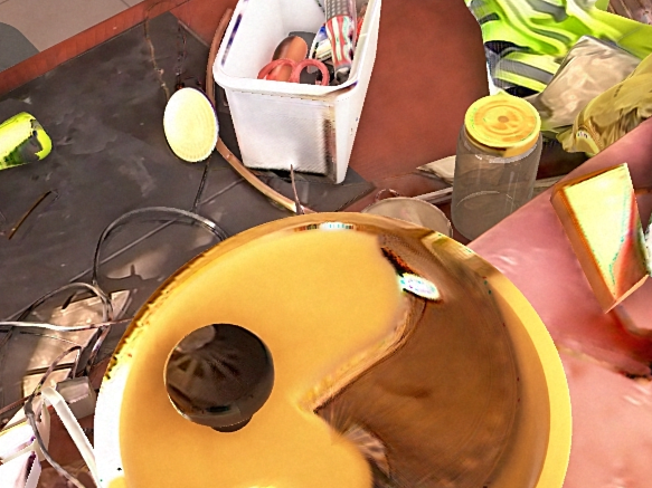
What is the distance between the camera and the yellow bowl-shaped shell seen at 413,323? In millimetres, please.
593 mm
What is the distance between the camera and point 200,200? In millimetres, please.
983 mm
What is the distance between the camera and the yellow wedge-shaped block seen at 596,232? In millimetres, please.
634 mm
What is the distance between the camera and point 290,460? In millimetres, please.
546 mm
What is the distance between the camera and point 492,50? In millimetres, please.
1057 mm
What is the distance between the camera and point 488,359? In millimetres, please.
561 mm
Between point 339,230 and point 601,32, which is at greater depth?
Point 601,32
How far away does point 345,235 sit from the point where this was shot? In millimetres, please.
581 mm
